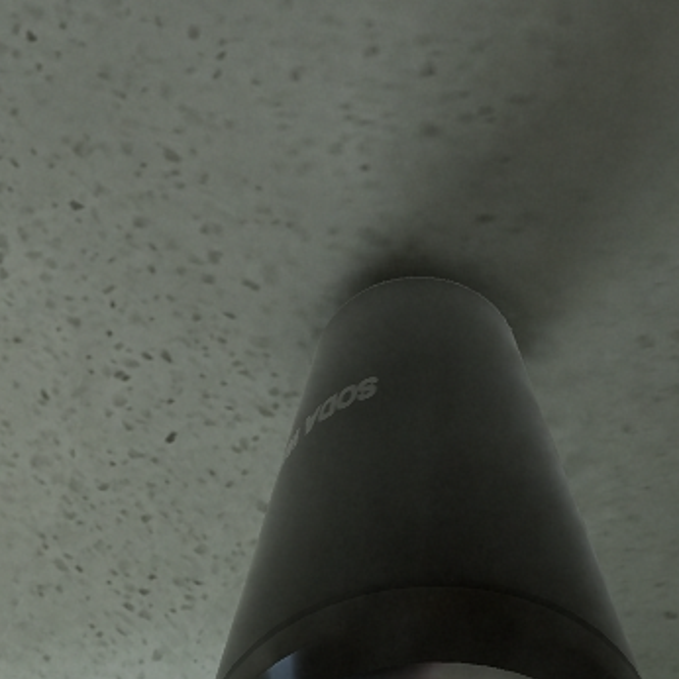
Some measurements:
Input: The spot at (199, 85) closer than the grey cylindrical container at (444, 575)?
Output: No
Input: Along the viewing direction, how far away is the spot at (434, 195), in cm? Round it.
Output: 23 centimetres from the camera.
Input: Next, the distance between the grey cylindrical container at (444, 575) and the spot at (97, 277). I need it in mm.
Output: It's about 171 millimetres.
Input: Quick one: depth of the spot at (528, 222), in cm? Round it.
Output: Looks like 23 centimetres.
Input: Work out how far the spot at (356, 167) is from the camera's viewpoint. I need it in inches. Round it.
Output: It's roughly 9 inches from the lens.
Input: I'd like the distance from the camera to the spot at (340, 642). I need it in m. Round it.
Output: I'd say 0.10 metres.
